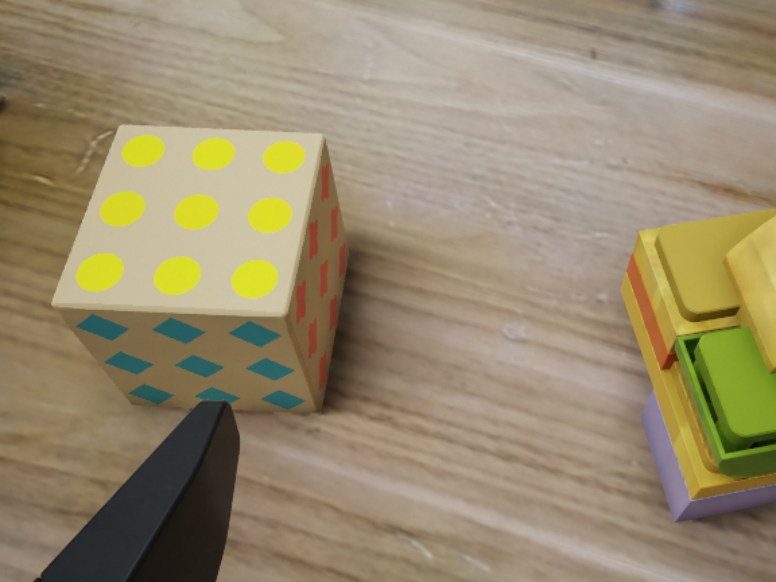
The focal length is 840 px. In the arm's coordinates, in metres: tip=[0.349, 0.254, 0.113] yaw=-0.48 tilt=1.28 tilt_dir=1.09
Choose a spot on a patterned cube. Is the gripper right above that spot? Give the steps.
Patterned cube: at (158, 279)
Where the gripper would land: below the image
Error right in the image ≈ -0.082 m
Error up in the image ≈ 0.056 m
Image right, in the arm's axes = (cos(yaw), sin(yaw)) = (cos(-0.48), sin(-0.48)) = (0.887, -0.462)
Image up, in the arm's axes = (-sin(yaw), cos(yaw)) = (0.462, 0.887)
Move = error right · image right + error up · image up = -0.082 · (0.887, -0.462) + 0.056 · (0.462, 0.887) = (-0.047, 0.088) m
Goal = tip + move = (0.349, 0.254) + (-0.047, 0.088) = (0.302, 0.342) m
Distance to move = √((-0.047)² + 0.088²) = 0.100 m
Lined up (within 0.02 m)? 0.100 ≥ 0.02, so no
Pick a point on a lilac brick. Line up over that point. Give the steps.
Lilac brick: at (772, 493)
Where the gripper would land: below the image
Error right in the image ≈ 0.073 m
Error up in the image ≈ 0.022 m
Image right, in the arm's axes = (cos(yaw), sin(yaw)) = (cos(-0.48), sin(-0.48)) = (0.887, -0.462)
Image up, in the arm's axes = (-sin(yaw), cos(yaw)) = (0.462, 0.887)
Move = error right · image right + error up · image up = 0.073 · (0.887, -0.462) + 0.022 · (0.462, 0.887) = (0.075, -0.014) m
Goal = tip + move = (0.349, 0.254) + (0.075, -0.014) = (0.424, 0.240) m
Distance to move = √(0.075² + (-0.014)²) = 0.076 m
Lined up before the move (within 0.02 m)? 0.076 ≥ 0.02, so no
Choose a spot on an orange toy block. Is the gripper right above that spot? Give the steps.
Orange toy block: at (632, 271)
Where the gripper would land: below the image
Error right in the image ≈ 0.036 m
Error up in the image ≈ 0.076 m
Image right, in the arm's axes = (cos(yaw), sin(yaw)) = (cos(-0.48), sin(-0.48)) = (0.887, -0.462)
Image up, in the arm's axes = (-sin(yaw), cos(yaw)) = (0.462, 0.887)
Move = error right · image right + error up · image up = 0.036 · (0.887, -0.462) + 0.076 · (0.462, 0.887) = (0.067, 0.051) m
Goal = tip + move = (0.349, 0.254) + (0.067, 0.051) = (0.416, 0.305) m
Distance to move = √(0.067² + 0.051²) = 0.084 m
Lined up (within 0.02 m)? 0.084 ≥ 0.02, so no
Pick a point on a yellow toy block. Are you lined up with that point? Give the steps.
Yellow toy block: at (668, 267)
Where the gripper would land: below the image
Error right in the image ≈ 0.041 m
Error up in the image ≈ 0.066 m
Image right, in the arm's axes = (cos(yaw), sin(yaw)) = (cos(-0.48), sin(-0.48)) = (0.887, -0.462)
Image up, in the arm's axes = (-sin(yaw), cos(yaw)) = (0.462, 0.887)
Move = error right · image right + error up · image up = 0.041 · (0.887, -0.462) + 0.066 · (0.462, 0.887) = (0.067, 0.040) m
Goal = tip + move = (0.349, 0.254) + (0.067, 0.040) = (0.416, 0.294) m
Distance to move = √(0.067² + 0.040²) = 0.078 m
Lined up (within 0.02 m)? 0.078 ≥ 0.02, so no
